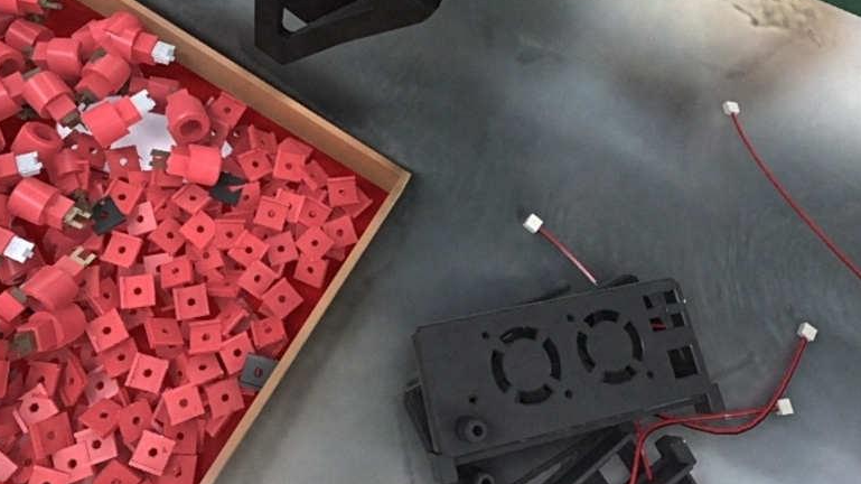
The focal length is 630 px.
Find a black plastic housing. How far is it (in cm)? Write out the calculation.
Pixel: (642, 389)
Edge pixels: (541, 301), (577, 434)
Apparent size = sqrt((577 - 541)^2 + (434 - 301)^2) = 138 px
Physical size ≈ 6.0 cm
Distance = focal length * physical size / apparent size = 630 * 6.0 / 138 = 27.4 cm
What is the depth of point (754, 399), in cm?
33.1
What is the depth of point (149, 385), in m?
0.261
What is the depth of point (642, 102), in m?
0.374
